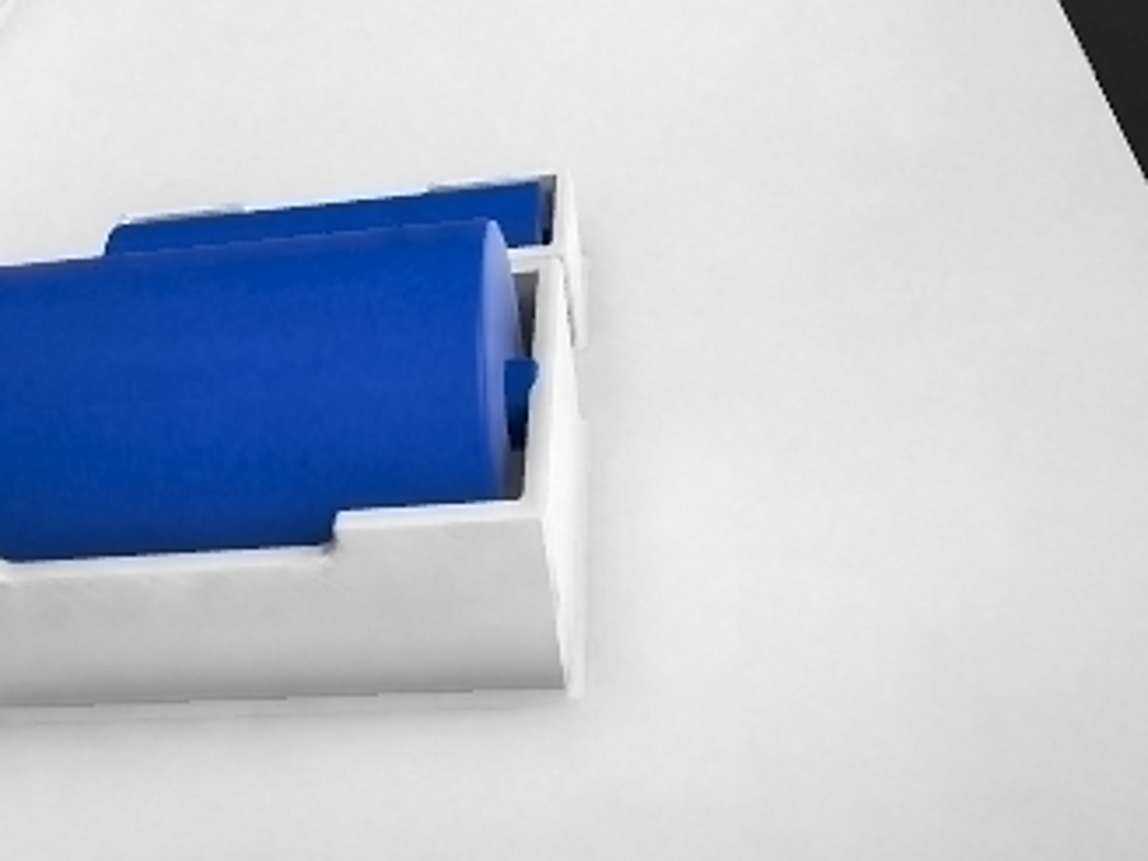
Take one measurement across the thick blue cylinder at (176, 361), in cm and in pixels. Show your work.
Real size: about 2.8 cm
Edges: (165, 249), (195, 552)
Apparent size = sqrt((195 - 165)^2 + (552 - 249)^2) = 304 px
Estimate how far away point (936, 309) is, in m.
0.174
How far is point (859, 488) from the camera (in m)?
0.155
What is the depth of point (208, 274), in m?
0.141
